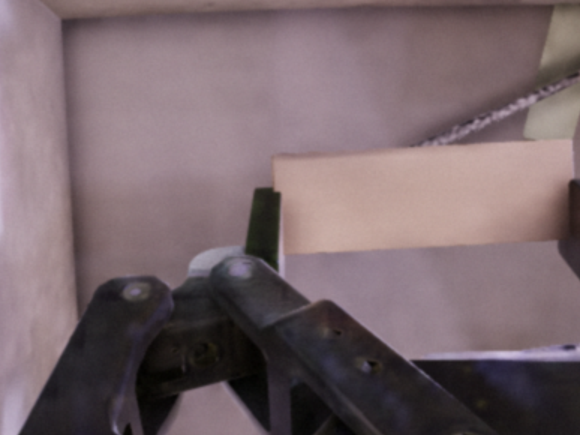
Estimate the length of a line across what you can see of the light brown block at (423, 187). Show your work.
Actual size: about 2.5 cm
Endpoints: (421, 147), (426, 247)
Size in the image = sqrt((426 - 421)^2 + (247 - 147)^2) = 100 px
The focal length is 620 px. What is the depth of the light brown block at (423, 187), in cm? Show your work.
Depth = focal length * actual size / size in the image = 620 * 2.5 / 100 = 15.5 cm
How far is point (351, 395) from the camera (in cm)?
8.1
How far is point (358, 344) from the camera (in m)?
0.089
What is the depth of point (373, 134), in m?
0.242
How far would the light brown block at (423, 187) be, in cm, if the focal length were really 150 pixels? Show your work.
Depth = focal length * actual size / size in the image = 150 * 2.5 / 100 = 3.8 cm
